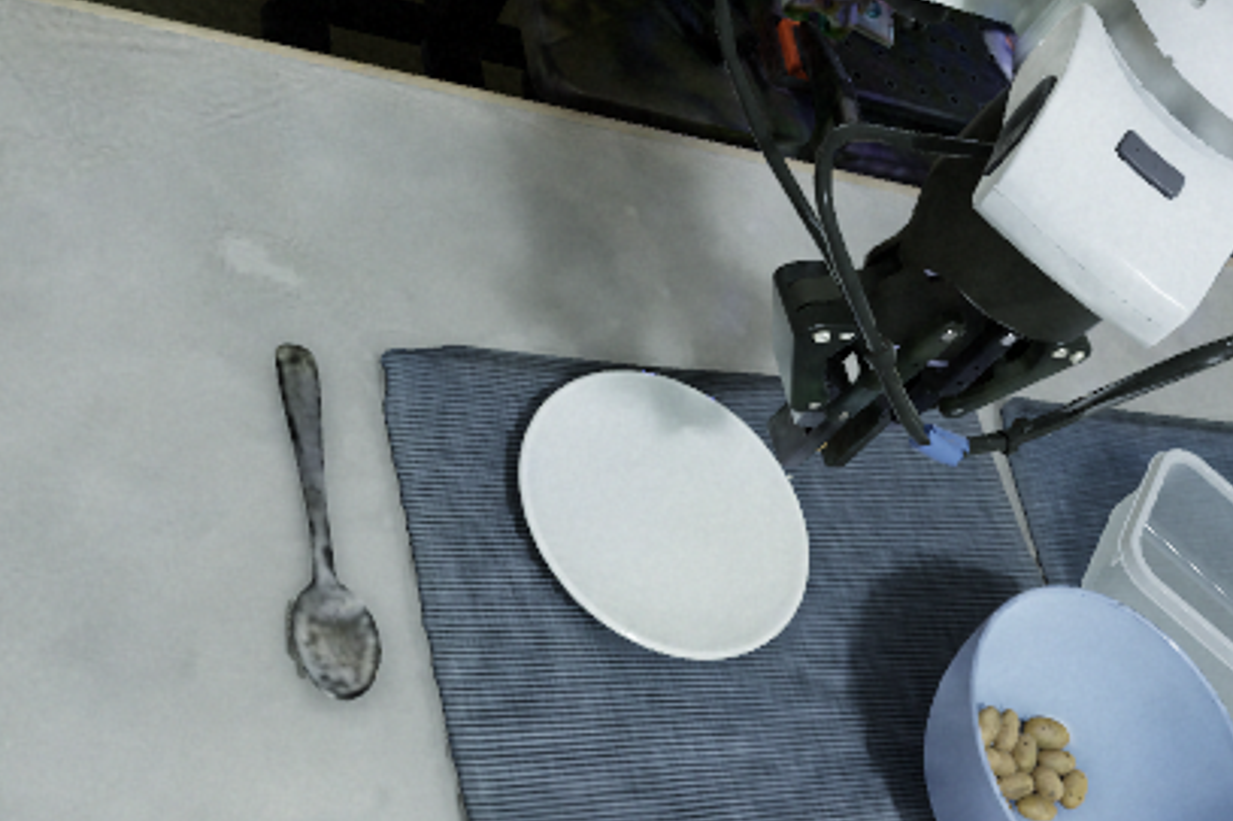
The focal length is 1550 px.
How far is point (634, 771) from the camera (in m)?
0.600
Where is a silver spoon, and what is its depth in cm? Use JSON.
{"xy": [328, 631], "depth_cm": 56.6}
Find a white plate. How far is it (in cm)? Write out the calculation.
Pixel: (713, 540)
Endpoints: (548, 398), (779, 629)
Span in pixels = √((779 − 548)² + (629 − 398)²) = 327 px
Physical span ≈ 13.8 cm
Distance from the camera = focal length × physical span / span in pixels = 1550 × 13.8 / 327 = 65.4 cm
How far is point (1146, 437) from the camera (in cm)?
86.5
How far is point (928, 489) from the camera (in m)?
0.759
